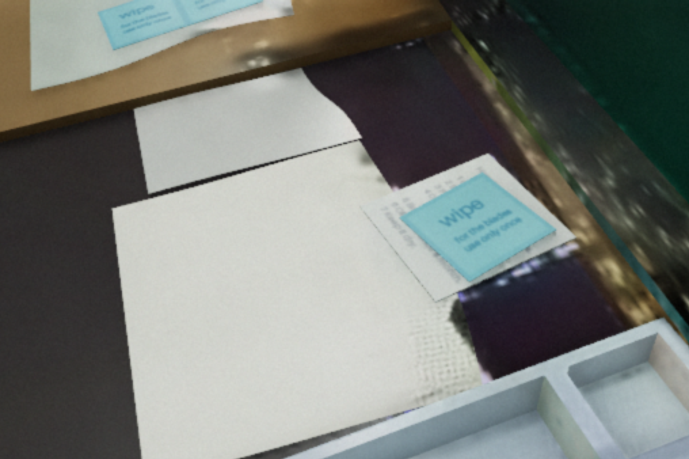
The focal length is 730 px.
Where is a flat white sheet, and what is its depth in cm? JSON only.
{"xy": [269, 116], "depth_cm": 42.0}
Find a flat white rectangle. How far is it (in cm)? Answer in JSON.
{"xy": [242, 315], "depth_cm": 32.9}
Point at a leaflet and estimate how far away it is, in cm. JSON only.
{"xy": [407, 198], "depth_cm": 36.5}
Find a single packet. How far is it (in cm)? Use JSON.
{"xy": [497, 224], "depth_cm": 34.3}
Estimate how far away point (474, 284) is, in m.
0.325
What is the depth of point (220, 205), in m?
0.379
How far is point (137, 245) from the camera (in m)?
0.368
